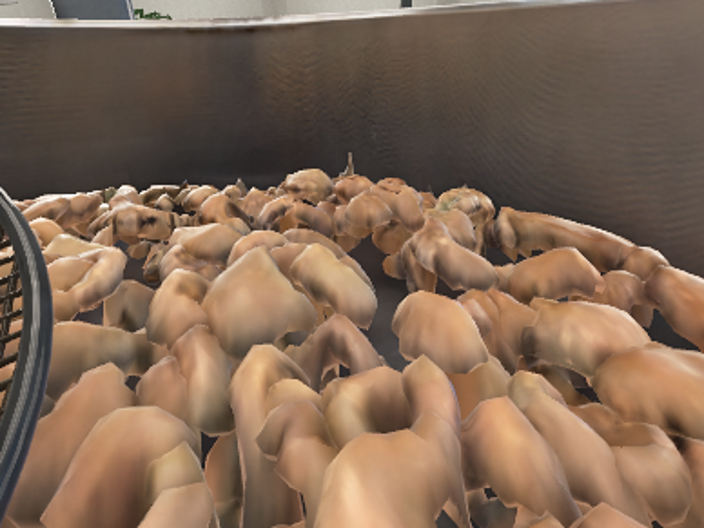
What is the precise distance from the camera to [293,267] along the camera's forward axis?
0.15 metres

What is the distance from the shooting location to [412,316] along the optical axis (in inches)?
4.31

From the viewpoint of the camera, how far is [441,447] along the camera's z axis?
2.87 inches

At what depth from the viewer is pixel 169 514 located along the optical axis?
6.3 centimetres

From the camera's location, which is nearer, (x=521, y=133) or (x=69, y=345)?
(x=69, y=345)

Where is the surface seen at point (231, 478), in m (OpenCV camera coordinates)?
(-0.034, 0.060, 0.104)

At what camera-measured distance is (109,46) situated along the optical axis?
24.1 centimetres

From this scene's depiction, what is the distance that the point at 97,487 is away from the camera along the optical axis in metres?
0.07

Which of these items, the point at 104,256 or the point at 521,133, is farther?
the point at 521,133

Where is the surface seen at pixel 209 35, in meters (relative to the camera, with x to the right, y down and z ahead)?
(-0.106, -0.171, 0.254)

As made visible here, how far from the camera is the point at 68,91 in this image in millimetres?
238

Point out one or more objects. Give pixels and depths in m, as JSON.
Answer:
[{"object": "loose fried rind", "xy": [265, 311], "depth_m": 0.116}]

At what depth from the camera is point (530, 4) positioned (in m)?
0.21

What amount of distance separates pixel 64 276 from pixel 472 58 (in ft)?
0.81

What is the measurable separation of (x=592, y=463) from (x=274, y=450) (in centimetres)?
6.6

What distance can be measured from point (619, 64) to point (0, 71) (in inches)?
14.54

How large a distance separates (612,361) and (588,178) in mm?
139

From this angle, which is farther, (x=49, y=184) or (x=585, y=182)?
(x=49, y=184)
